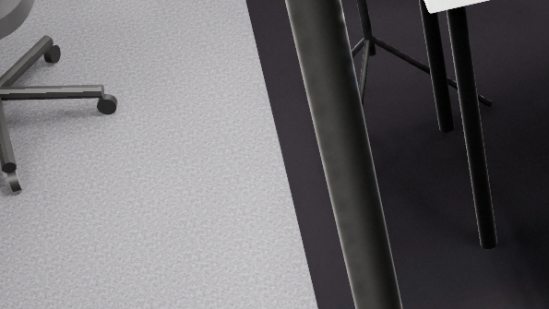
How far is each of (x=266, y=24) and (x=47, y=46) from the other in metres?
0.649

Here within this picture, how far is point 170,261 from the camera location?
137.54 inches

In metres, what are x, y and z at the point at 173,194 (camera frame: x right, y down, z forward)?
(-0.260, 0.103, 3.693)

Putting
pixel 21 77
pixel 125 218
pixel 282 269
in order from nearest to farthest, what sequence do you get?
pixel 282 269
pixel 125 218
pixel 21 77

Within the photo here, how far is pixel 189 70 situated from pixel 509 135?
3.295ft

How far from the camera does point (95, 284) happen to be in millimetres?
3482

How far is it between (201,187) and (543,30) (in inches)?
41.49

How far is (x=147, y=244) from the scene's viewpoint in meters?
3.559

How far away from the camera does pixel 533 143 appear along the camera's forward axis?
3564 millimetres

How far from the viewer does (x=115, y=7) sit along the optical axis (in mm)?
4469

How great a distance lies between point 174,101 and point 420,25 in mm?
733

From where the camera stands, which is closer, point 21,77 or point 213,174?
point 213,174

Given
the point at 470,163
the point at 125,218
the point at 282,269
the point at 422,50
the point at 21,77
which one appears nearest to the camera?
the point at 470,163

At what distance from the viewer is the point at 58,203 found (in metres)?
3.758

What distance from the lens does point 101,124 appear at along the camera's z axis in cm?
399.5

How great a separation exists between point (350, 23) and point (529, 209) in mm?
996

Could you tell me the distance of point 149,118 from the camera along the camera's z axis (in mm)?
3974

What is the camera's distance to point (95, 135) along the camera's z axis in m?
3.963

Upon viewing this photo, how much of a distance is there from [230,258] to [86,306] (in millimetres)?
363

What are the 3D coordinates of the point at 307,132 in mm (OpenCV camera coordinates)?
(88, -59, 3781)

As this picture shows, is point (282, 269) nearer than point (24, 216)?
Yes

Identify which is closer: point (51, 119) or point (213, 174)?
point (213, 174)

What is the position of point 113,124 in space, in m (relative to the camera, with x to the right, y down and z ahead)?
(-0.451, -0.085, 3.988)
